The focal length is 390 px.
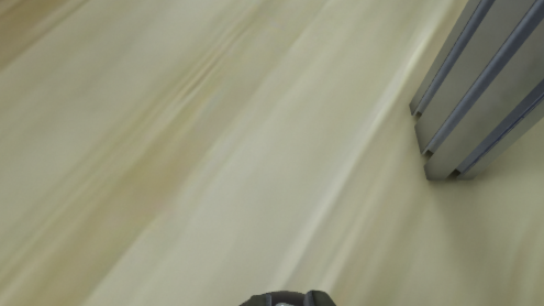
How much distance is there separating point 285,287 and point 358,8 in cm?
21.8

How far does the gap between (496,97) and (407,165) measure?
80mm

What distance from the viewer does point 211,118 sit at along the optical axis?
25.2 cm

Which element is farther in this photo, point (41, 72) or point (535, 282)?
point (41, 72)

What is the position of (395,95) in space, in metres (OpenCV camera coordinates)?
(0.083, -0.038, 0.266)

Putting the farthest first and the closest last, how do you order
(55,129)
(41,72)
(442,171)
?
(41,72) > (55,129) > (442,171)

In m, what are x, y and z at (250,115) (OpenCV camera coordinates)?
(-0.014, -0.024, 0.254)

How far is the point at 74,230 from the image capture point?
213 millimetres

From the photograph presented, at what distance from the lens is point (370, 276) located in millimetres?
205

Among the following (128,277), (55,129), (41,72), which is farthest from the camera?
(41,72)

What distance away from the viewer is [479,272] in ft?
0.682

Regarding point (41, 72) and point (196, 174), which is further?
point (41, 72)

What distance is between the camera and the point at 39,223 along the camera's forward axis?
0.703 feet

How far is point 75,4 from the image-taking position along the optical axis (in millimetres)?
299

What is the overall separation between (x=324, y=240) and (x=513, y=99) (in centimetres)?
11.3

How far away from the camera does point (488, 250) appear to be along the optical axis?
21.4 cm

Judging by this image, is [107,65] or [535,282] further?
[107,65]

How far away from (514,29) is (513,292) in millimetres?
135

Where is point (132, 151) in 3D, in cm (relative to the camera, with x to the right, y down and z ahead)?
(-8.6, -0.1, 23.9)

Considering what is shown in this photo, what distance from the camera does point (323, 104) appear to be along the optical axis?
260 millimetres

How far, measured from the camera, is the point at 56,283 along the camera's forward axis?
199 mm

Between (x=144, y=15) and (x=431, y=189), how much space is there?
0.236 metres

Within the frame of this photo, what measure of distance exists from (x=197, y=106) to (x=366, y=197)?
122 mm
